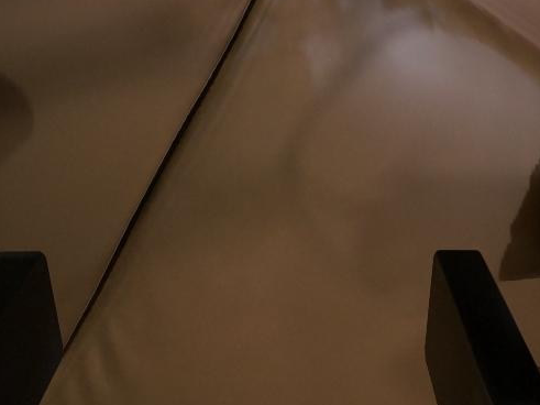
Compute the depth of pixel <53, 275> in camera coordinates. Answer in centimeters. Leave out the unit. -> 48.8
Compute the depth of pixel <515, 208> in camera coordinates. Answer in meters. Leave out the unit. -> 0.522
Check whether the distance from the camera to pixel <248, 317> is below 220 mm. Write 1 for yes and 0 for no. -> 0
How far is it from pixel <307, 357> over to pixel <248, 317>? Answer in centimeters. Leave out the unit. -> 7.1
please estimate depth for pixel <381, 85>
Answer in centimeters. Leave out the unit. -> 44.4
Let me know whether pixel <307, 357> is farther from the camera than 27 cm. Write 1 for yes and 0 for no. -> 1
